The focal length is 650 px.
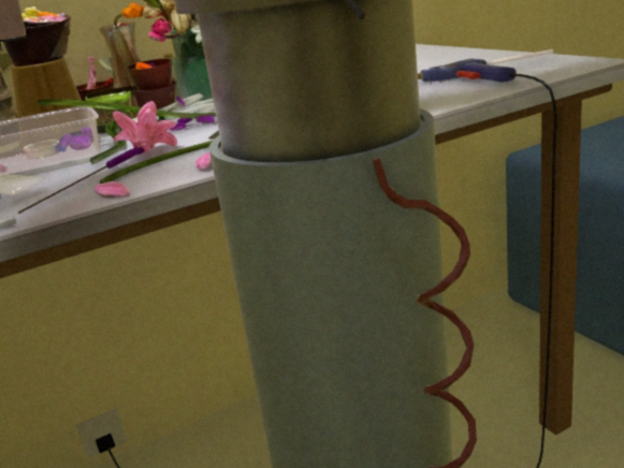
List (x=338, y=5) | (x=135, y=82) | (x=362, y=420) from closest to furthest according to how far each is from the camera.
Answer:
(x=338, y=5) < (x=362, y=420) < (x=135, y=82)

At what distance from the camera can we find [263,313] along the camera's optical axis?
0.506 meters

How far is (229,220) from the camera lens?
1.634 feet

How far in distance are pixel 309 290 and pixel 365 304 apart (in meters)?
0.042

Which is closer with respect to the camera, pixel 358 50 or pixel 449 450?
pixel 358 50

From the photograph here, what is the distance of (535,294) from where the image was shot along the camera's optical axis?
1.681 m

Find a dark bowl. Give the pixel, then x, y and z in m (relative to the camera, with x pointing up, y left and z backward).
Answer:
(39, 42), at (0.275, 0.391, -0.928)

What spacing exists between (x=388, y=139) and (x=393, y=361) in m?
0.172

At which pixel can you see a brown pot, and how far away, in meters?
[156,73], 1.014 meters

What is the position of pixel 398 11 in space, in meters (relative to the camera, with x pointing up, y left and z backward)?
(0.149, -0.058, -0.436)

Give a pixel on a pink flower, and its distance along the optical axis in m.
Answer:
[148, 131], 0.850 m

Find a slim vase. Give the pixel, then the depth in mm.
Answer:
(118, 42), 1043 mm

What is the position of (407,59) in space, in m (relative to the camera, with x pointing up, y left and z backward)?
(0.122, -0.067, -0.455)

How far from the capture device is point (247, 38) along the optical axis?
1.382 feet

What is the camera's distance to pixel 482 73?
1001mm

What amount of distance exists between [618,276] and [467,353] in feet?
3.677

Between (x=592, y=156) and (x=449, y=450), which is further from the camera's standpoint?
(x=592, y=156)

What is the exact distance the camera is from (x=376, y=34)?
425mm

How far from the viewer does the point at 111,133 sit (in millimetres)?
923

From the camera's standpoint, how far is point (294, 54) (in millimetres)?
416

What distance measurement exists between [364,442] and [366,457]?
1.6cm
